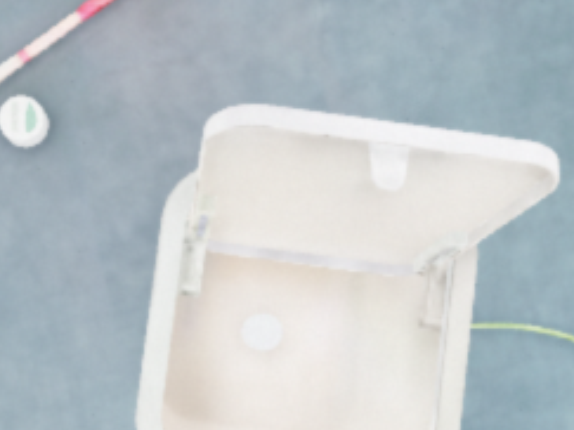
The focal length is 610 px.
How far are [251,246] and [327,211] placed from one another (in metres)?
0.053

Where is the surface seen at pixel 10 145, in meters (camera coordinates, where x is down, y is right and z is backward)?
(-0.048, -0.189, -0.405)

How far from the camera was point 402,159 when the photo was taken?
198 millimetres

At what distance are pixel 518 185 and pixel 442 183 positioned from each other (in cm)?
2.4

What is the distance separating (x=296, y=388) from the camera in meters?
0.409

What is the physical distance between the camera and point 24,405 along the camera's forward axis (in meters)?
0.375

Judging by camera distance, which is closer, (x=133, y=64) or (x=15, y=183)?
(x=15, y=183)

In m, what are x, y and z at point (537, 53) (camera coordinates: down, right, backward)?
(-0.111, 0.173, -0.489)

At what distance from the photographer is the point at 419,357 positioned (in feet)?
1.021

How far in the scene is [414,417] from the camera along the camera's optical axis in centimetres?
30.3

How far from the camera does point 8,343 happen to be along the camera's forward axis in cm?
38.0

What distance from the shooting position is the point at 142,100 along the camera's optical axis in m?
0.429

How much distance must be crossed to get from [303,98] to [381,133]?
267 mm

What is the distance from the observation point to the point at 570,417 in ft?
1.460

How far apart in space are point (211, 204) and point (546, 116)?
1.069 ft
